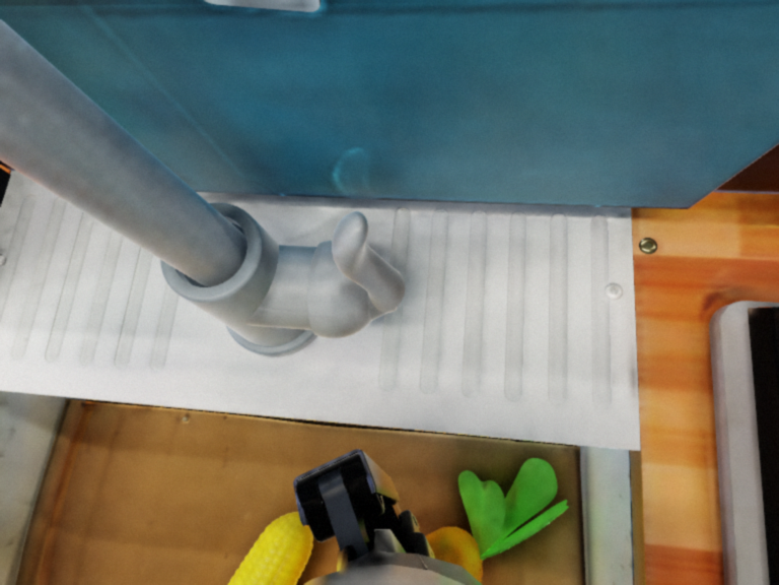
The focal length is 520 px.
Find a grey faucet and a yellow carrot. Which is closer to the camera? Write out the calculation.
Grey faucet: at (140, 202), depth ≈ 12.1 cm
Yellow carrot: at (502, 517), depth ≈ 27.0 cm
Comparison: 12.1 < 27.0
Closer: grey faucet
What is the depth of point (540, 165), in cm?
16.3
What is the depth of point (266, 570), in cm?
27.2
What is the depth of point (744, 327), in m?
0.206
